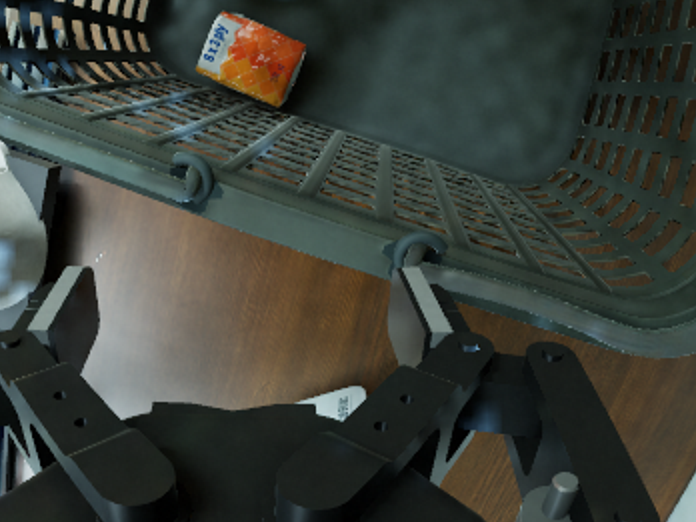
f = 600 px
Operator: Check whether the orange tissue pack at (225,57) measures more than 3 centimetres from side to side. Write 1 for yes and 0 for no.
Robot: 1
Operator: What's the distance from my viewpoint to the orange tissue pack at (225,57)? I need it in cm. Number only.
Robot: 45.7
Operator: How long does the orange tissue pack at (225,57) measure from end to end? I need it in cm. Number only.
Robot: 7.5
